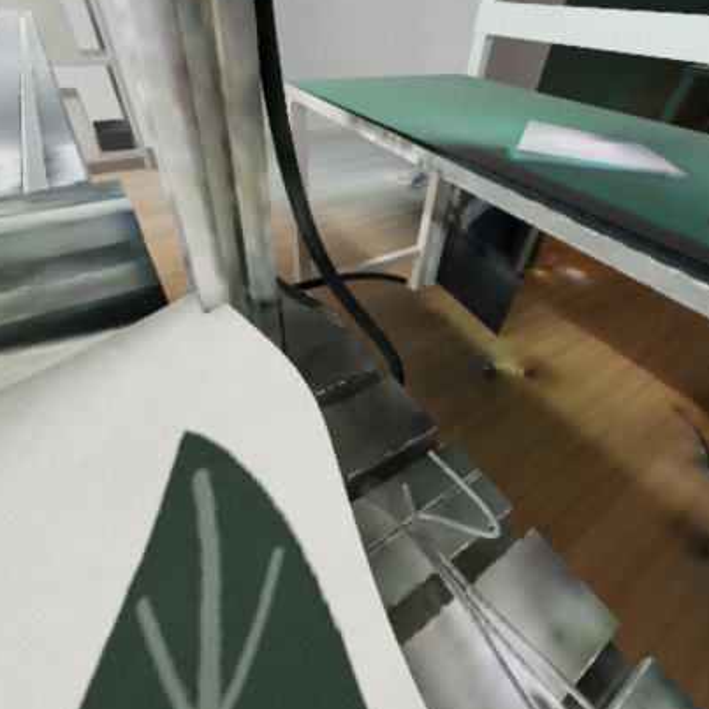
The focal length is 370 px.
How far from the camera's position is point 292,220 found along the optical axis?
1001 millimetres

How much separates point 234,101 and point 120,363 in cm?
9.8

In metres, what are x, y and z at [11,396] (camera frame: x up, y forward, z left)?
(-0.015, 0.136, 0.127)

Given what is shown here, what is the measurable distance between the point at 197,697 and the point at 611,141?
30.47 inches

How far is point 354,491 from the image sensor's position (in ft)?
0.478

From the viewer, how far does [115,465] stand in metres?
0.116

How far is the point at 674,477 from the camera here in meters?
0.962

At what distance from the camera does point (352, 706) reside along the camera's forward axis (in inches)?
3.07

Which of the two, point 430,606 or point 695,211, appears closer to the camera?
point 430,606

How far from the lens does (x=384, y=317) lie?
53.43 inches

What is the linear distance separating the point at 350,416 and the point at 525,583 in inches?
3.20

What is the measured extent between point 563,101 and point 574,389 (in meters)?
0.798

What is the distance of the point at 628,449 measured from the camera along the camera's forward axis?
101.4 cm

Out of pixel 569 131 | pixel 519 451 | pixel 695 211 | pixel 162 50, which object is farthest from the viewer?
pixel 519 451

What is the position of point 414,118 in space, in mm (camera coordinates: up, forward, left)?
(404, 607, -102)

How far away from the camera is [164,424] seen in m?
0.118

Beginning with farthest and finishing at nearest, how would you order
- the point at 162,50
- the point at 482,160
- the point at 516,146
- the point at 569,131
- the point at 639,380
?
the point at 639,380, the point at 569,131, the point at 516,146, the point at 482,160, the point at 162,50

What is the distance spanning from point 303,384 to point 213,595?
0.056 m

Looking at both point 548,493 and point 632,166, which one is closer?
point 632,166

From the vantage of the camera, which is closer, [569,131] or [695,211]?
[695,211]

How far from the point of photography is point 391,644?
0.269 ft

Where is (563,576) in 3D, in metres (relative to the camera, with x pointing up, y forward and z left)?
(-0.069, 0.119, -0.066)

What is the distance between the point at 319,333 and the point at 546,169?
1.460 feet
